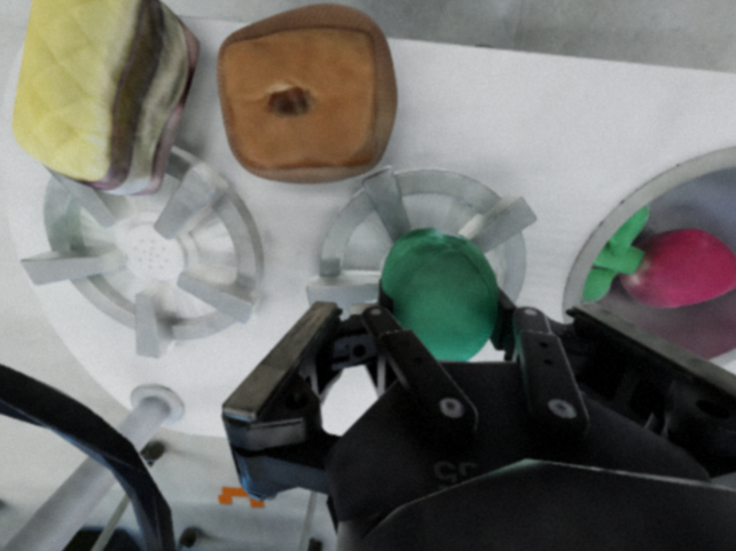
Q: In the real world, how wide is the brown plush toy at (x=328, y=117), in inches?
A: ~2.8 in.
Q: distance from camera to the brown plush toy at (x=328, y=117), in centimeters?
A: ~11.7 cm.
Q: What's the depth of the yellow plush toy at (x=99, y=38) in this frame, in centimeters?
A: ~11.4 cm.
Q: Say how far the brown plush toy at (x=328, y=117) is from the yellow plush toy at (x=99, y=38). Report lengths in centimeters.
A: ~8.9 cm.
